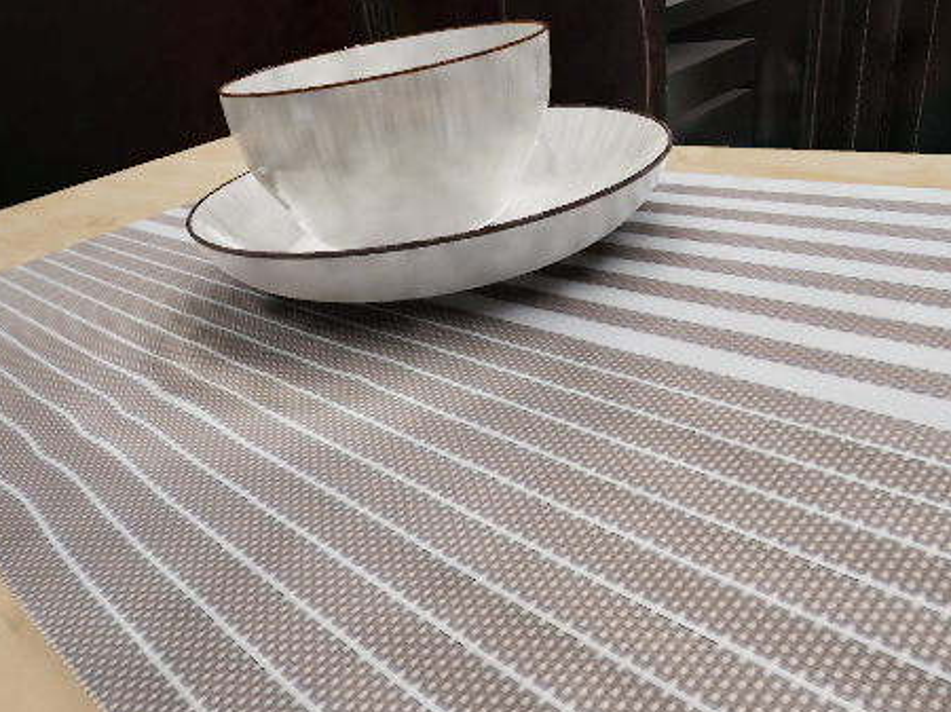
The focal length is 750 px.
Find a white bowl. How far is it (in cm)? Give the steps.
Position in the image: (461, 165)
Endpoints: (247, 167), (544, 113)
Size in the image = √((544 - 247)² + (167 - 113)²) = 302 px
True size ≈ 9.9 cm
Depth = focal length · true size / size in the image = 750 · 9.9 / 302 = 24.6 cm
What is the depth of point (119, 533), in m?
0.17
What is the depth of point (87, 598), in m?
0.16
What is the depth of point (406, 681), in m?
0.12
